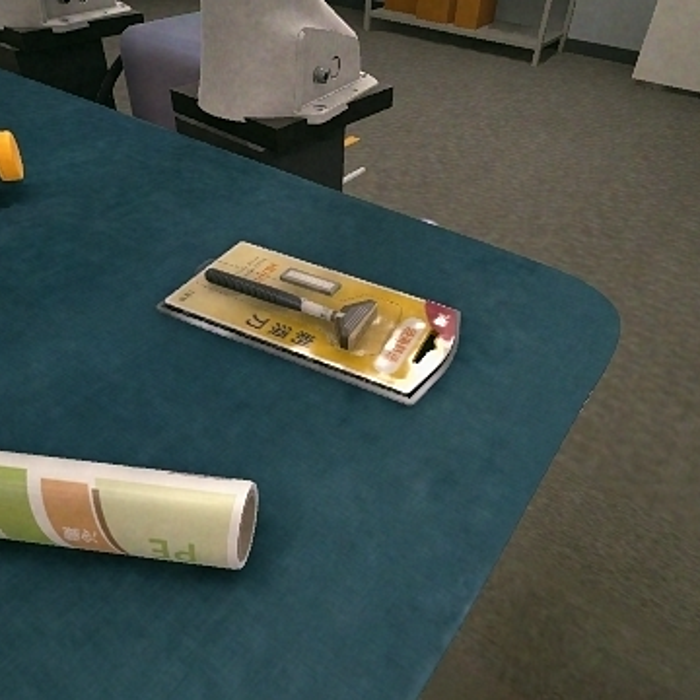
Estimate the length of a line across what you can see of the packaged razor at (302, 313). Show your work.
Actual span ≈ 18.4 cm
Edge pixels: (194, 278), (451, 363)
Apparent span = √((451 - 194)² + (363 - 278)²) = 271 px
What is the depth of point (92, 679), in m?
0.225
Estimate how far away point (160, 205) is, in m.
0.511
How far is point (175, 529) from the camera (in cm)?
24.1
